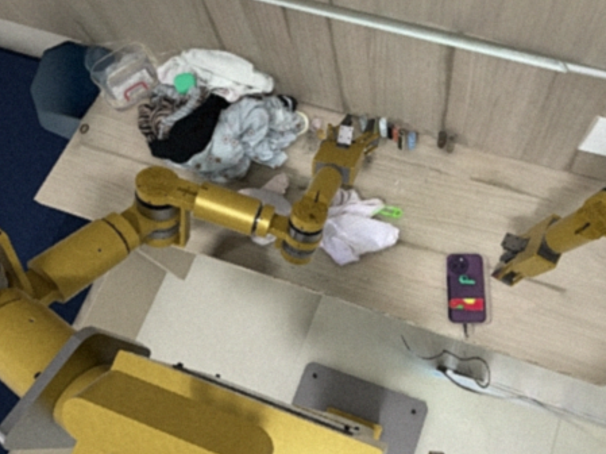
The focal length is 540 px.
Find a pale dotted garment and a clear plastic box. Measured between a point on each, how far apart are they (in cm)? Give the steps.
Pale dotted garment: pixel (355, 214), depth ≈ 118.7 cm
Clear plastic box: pixel (138, 79), depth ≈ 132.9 cm
Offset in the image plane ≈ 63.8 cm
Depth offset = 132.9 - 118.7 = 14.2 cm
Distance = √(offset in the image plane² + depth offset²) = √(63.8² + 14.2²) = 65.4 cm
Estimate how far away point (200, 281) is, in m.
2.044
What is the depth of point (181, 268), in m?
1.994
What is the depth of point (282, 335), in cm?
195.3
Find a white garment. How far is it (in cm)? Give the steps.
Pixel: (234, 80)
Edges: (168, 60), (272, 89)
Apparent size = √((272 - 168)² + (89 - 60)²) = 108 px
Actual size ≈ 26.3 cm
Distance = focal length · actual size / apparent size = 540 · 26.3 / 108 = 131.5 cm
